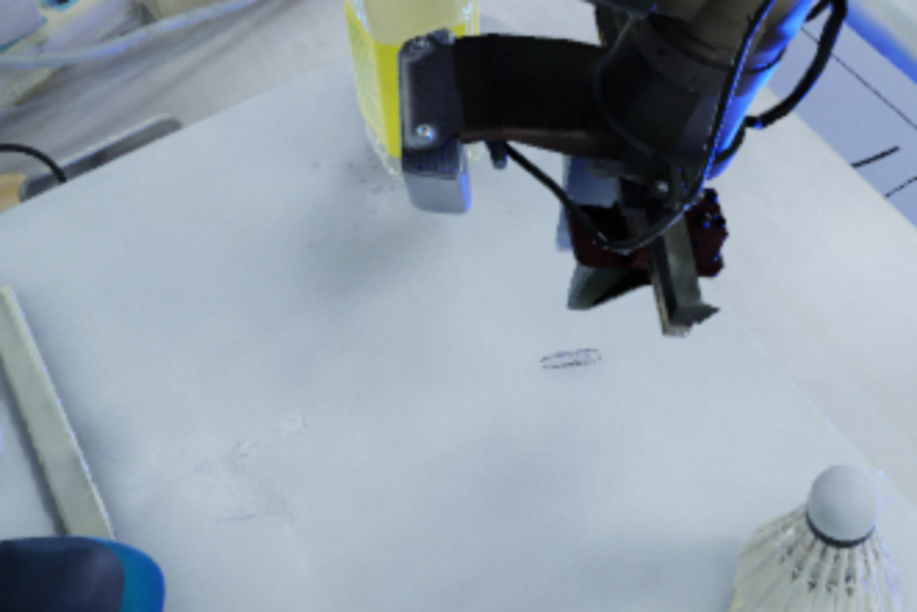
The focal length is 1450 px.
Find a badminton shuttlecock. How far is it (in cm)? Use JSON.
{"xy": [793, 610], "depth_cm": 54.8}
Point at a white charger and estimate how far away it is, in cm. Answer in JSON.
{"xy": [1, 6], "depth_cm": 82.0}
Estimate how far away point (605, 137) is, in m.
0.521
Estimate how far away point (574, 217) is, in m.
0.522
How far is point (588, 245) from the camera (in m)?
0.537
